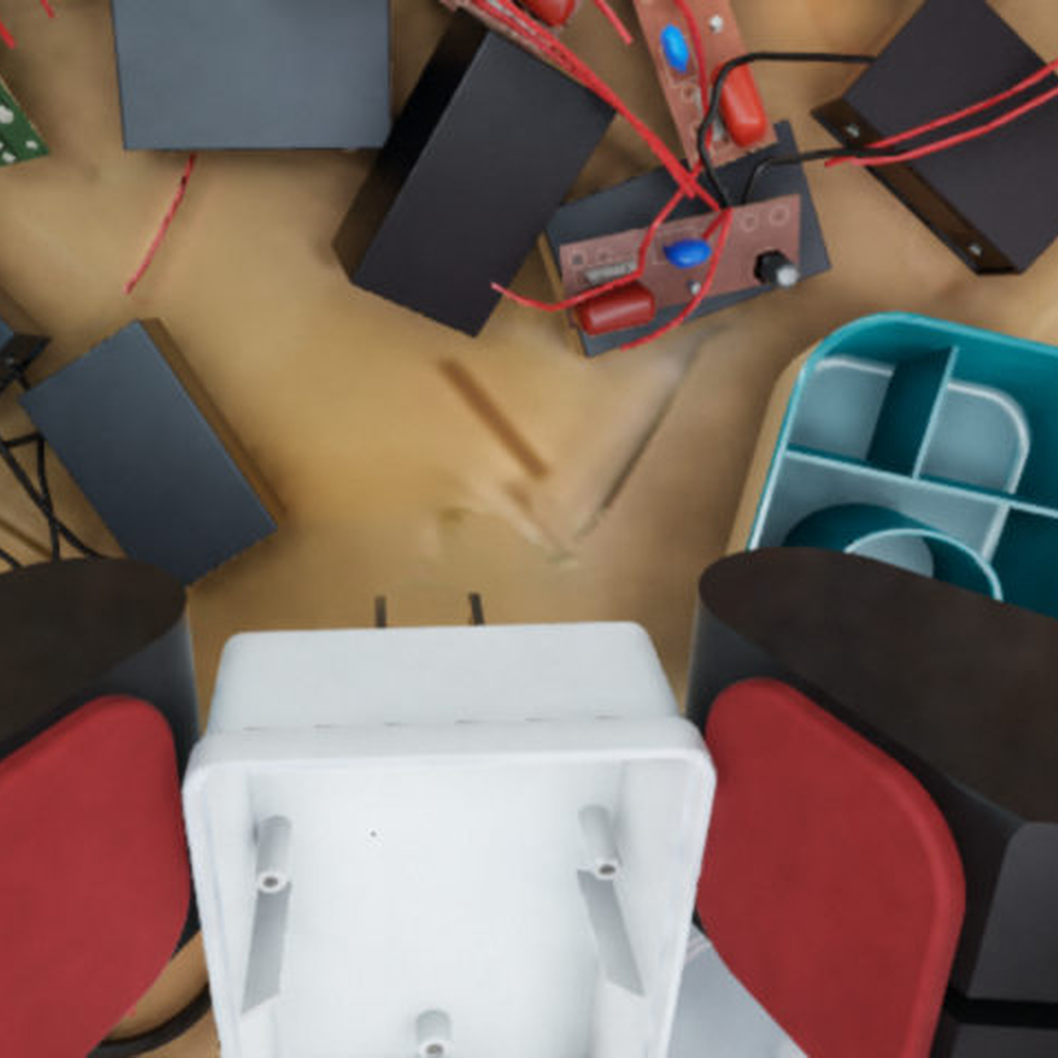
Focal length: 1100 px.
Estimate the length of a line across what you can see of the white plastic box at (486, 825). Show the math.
Real span ≈ 5.3 cm
Edges: (185, 825), (709, 825)
Apparent span = 709 − 185 = 524 px
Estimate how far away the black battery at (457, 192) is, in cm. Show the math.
Real span ≈ 4.8 cm
Edges: (392, 301), (540, 55)
Apparent span = √((540 − 392)² + (301 − 55)²) = 287 px
Distance from the camera = focal length × real span ÷ apparent span = 1100 × 4.8 ÷ 287 = 18.4 cm
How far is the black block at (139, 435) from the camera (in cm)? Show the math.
Real span ≈ 4.7 cm
Edges: (84, 353), (224, 562)
Apparent span = √((224 − 84)² + (562 − 353)²) = 252 px
Distance from the camera = focal length × real span ÷ apparent span = 1100 × 4.7 ÷ 252 = 20.5 cm
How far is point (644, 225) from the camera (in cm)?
20.1
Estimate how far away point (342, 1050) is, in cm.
16.5
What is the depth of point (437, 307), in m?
0.202
